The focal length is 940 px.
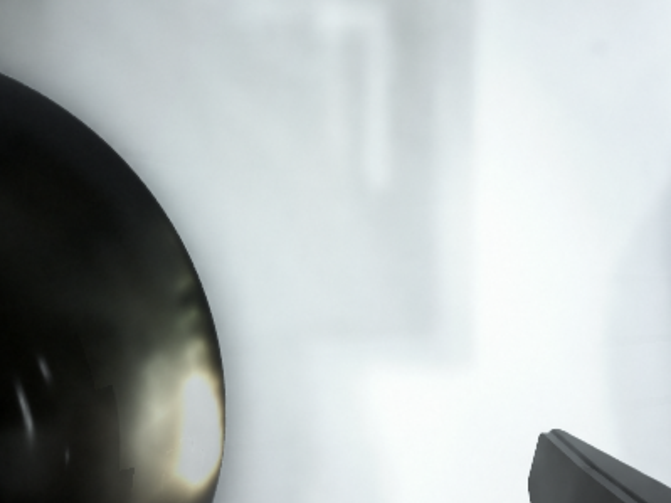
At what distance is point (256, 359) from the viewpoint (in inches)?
10.56

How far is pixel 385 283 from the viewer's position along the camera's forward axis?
265mm

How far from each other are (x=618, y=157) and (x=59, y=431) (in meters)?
0.16

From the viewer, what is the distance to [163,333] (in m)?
0.25

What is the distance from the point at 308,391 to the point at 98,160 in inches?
3.41

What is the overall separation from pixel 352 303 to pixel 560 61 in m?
0.09

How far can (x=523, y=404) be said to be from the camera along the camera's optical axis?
26.8 cm

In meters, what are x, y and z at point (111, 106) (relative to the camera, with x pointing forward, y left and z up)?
(0.261, 0.062, 0.040)

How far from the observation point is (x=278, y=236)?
0.867 feet

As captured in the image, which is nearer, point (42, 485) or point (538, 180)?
point (42, 485)

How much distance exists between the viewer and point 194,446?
0.844ft

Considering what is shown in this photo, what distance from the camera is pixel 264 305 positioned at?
267mm

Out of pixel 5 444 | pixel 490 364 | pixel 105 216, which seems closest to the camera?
pixel 5 444

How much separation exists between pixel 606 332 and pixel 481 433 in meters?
0.04

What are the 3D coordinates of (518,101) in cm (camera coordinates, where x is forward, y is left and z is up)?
(25.8, -5.0, 4.1)

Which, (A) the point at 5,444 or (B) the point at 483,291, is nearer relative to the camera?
(A) the point at 5,444

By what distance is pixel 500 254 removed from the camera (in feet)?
0.86

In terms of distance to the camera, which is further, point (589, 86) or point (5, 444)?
point (589, 86)

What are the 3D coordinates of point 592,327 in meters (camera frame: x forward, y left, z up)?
(0.265, -0.072, -0.021)

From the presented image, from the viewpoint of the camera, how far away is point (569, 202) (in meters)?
0.26

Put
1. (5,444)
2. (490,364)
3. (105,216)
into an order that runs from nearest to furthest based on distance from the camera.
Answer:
(5,444), (105,216), (490,364)

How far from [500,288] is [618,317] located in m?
0.03

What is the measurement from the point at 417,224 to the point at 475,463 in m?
0.07
